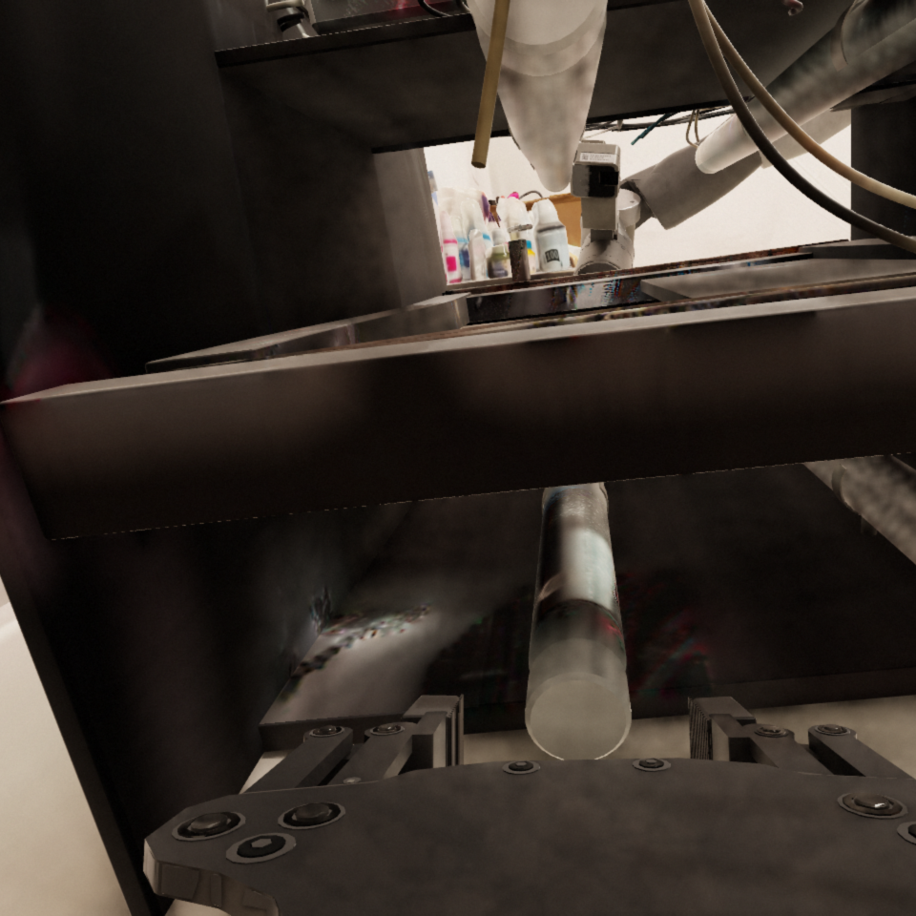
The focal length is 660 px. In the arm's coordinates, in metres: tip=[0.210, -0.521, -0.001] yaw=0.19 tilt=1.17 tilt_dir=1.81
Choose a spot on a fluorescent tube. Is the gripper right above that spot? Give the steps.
Fluorescent tube: at (583, 665)
Spot straight below the gripper: (596, 880)
Gap right in the picture ~ 0.002 m
Gap up in the picture ~ 0.015 m
Picture right, in the arm's axes = (cos(yaw), sin(yaw)) = (cos(0.19), sin(0.19)) = (0.982, 0.189)
Picture up, in the arm's axes = (-sin(yaw), cos(yaw)) = (-0.189, 0.982)
Move = gap right * picture right + gap up * picture up = 0.002 * (0.982, 0.189) + 0.015 * (-0.189, 0.982) = (-0.001, 0.015) m
Target = tip + move = (0.210, -0.521) + (-0.001, 0.015) = (0.209, -0.506) m
Length of the move = sqrt((-0.001)**2 + 0.015**2) = 0.015 m
Lined up (within 0.02 m)? 0.015 < 0.02, so yes
